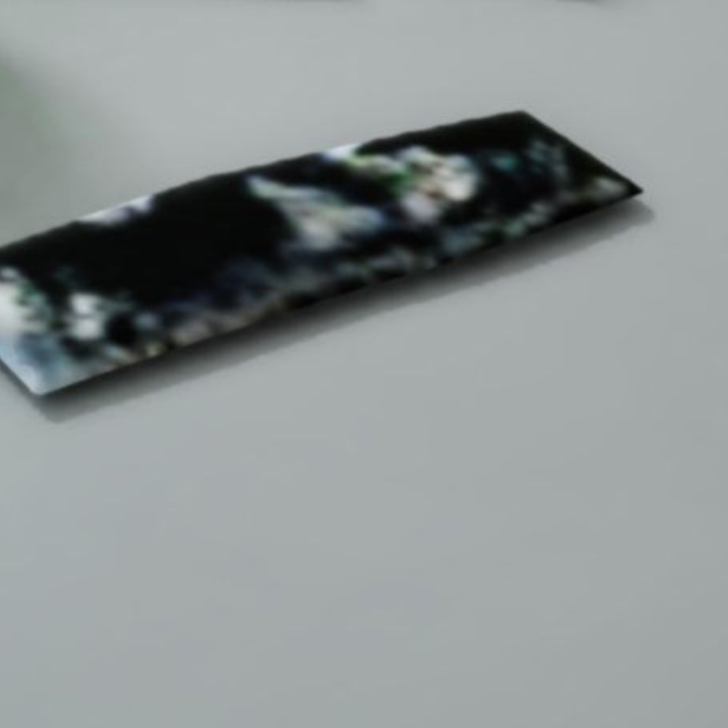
Depth estimate for the dark strip at (x=79, y=307), please. [centimeters]
36.3 centimeters
Report the depth value at the point at (x=698, y=527). [centimeters]
33.5 centimeters
Answer this for the image: the point at (x=678, y=527) closer to the camera than the point at (x=564, y=195)?
Yes
Does the camera see the point at (x=574, y=629) at a greater distance than the point at (x=535, y=346)?
No
Could you estimate how far the point at (x=298, y=621) is from the camera (centimeters)?
31.4 centimeters
camera to the point at (x=669, y=343) distance pls
[centimeters]
37.2 centimeters
